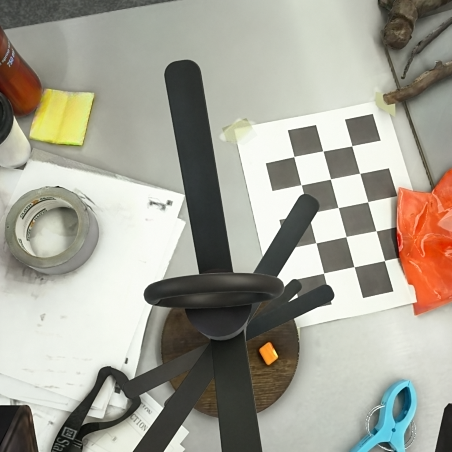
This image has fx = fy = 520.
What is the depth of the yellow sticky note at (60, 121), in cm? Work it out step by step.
Real size ≈ 7.7 cm
Endpoints: (56, 144), (67, 91)
Apparent size = √((67 − 56)² + (144 − 91)²) = 54 px
Distance from the camera = focal length × real size / apparent size = 520 × 7.7 / 54 = 74.1 cm
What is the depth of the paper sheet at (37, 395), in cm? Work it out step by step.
Real size ≈ 1.9 cm
Endpoints: (35, 403), (40, 387)
Apparent size = √((40 − 35)² + (403 − 387)²) = 17 px
Distance from the camera = focal length × real size / apparent size = 520 × 1.9 / 17 = 58.1 cm
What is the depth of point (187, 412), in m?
0.24
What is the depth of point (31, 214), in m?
0.65
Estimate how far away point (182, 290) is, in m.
0.11
